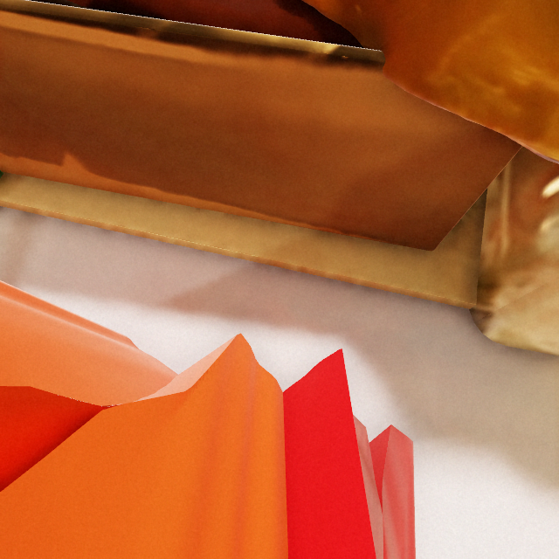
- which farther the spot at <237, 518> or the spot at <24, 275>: The spot at <24, 275>.
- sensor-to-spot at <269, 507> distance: 10.2 cm.
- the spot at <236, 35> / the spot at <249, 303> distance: 8.4 cm.
